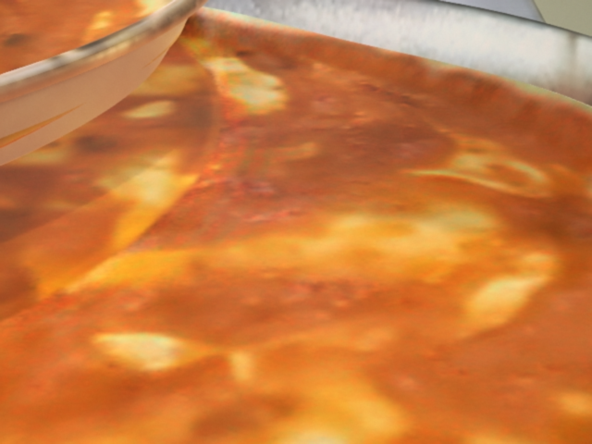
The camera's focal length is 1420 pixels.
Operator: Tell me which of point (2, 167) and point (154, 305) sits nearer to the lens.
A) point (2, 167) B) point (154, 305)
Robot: B) point (154, 305)
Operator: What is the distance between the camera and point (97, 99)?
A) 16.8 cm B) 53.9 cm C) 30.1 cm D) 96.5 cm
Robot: C) 30.1 cm
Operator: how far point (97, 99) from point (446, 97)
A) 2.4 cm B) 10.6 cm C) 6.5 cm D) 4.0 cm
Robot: B) 10.6 cm
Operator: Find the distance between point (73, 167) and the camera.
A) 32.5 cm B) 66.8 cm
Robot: A) 32.5 cm
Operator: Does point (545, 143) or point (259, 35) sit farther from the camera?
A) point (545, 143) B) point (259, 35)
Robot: B) point (259, 35)
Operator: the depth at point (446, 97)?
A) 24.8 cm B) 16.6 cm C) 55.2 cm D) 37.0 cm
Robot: D) 37.0 cm
